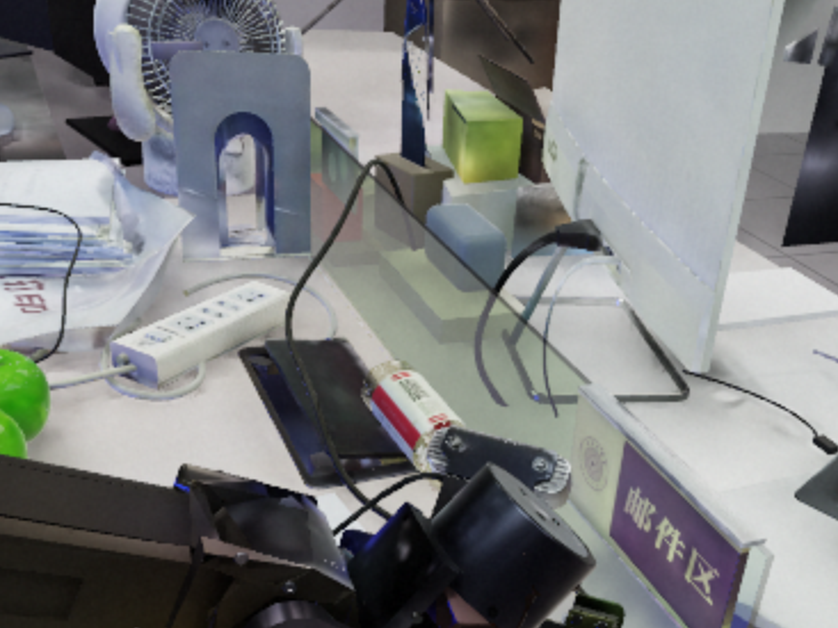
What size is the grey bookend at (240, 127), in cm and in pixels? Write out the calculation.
Actual size ≈ 24.0 cm
Endpoints: (239, 52), (242, 260)
Apparent size = √((242 − 239)² + (260 − 52)²) = 208 px
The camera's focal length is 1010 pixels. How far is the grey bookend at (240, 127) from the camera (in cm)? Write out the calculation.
Distance from the camera = focal length × actual size / apparent size = 1010 × 24.0 / 208 = 116.5 cm
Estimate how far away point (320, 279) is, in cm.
119.9
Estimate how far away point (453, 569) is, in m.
0.38
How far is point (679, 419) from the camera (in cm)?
100.7
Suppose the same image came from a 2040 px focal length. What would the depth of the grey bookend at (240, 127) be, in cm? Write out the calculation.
Distance from the camera = focal length × actual size / apparent size = 2040 × 24.0 / 208 = 235.4 cm
